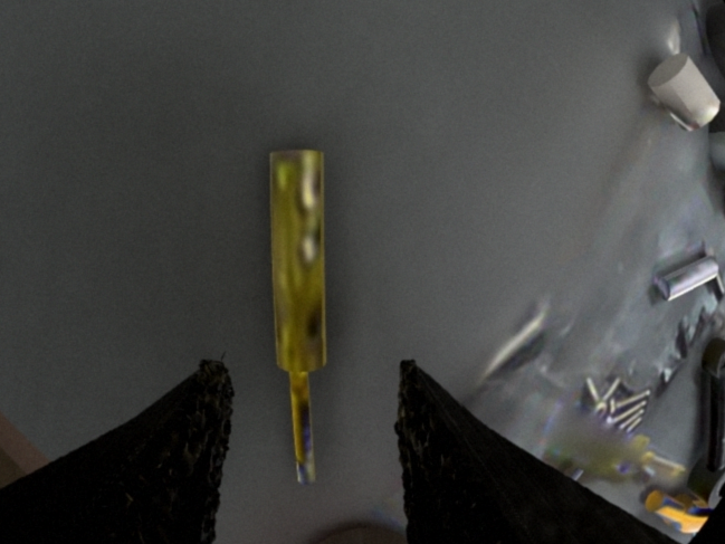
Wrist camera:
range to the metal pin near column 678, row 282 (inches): 5.6
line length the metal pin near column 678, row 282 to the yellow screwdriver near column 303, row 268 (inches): 5.8
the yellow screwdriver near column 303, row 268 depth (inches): 4.8
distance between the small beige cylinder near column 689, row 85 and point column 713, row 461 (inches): 7.2
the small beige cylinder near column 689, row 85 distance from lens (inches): 4.6
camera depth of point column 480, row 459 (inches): 2.2
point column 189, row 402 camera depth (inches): 2.9
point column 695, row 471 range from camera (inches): 6.6
